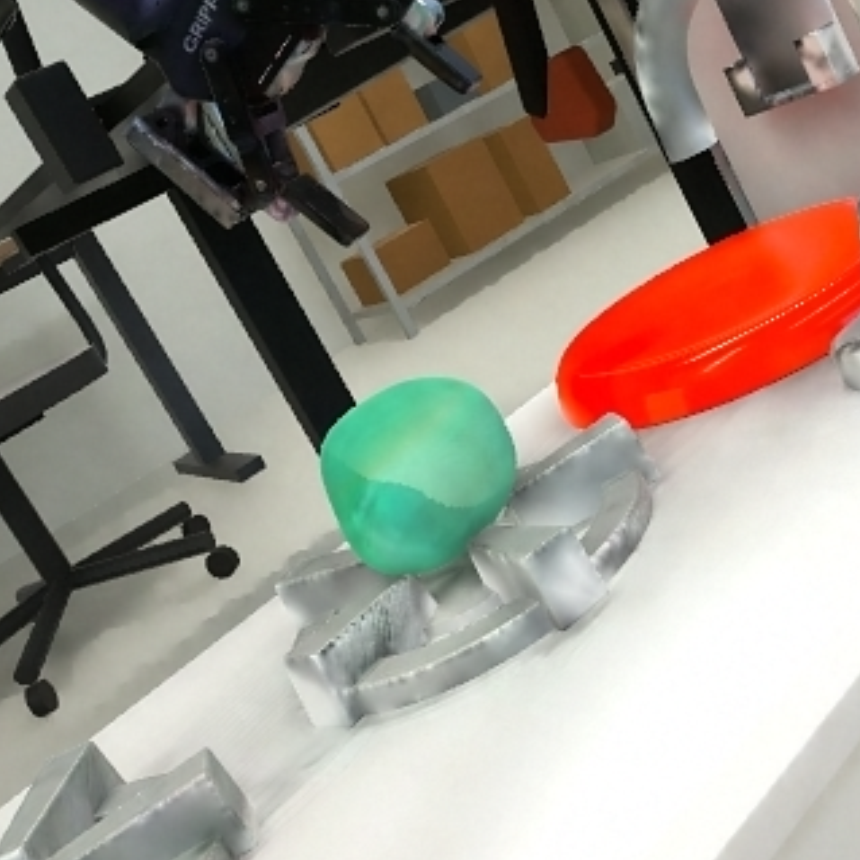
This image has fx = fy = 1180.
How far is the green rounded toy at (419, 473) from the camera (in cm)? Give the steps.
Real span ≈ 6.3 cm
Endpoints: (334, 516), (509, 429)
Span in pixels = √((509 - 334)² + (516 - 429)²) = 195 px
Depth = focal length × real span / span in pixels = 1180 × 6.3 / 195 = 38.1 cm
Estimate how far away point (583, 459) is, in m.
0.401
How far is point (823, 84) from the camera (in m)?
0.567
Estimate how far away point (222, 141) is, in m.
0.756
